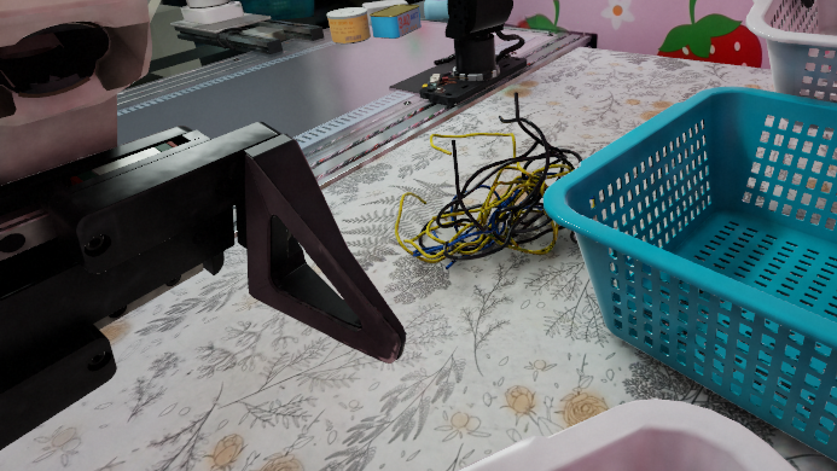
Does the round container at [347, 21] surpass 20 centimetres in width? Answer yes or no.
No
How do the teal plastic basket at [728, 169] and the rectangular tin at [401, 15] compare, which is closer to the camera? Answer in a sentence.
The teal plastic basket is the nearer one.
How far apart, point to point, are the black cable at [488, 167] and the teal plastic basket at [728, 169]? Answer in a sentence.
It's about 21.3 centimetres.
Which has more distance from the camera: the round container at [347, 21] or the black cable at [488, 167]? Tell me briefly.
Looks like the round container.
